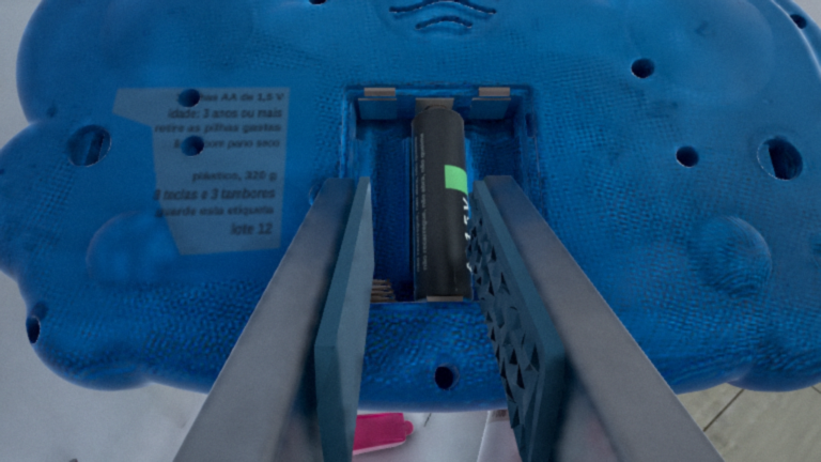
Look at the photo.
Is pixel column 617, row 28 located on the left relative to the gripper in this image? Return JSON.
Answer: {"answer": false}
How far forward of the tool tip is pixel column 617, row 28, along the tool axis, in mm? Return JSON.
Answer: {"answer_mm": 50}
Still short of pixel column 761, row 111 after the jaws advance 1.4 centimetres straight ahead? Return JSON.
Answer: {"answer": true}
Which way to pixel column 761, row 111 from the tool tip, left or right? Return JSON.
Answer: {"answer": "right"}
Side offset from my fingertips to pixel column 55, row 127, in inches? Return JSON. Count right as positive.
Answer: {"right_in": -3.5}
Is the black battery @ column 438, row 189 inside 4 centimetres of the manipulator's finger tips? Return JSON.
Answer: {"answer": true}
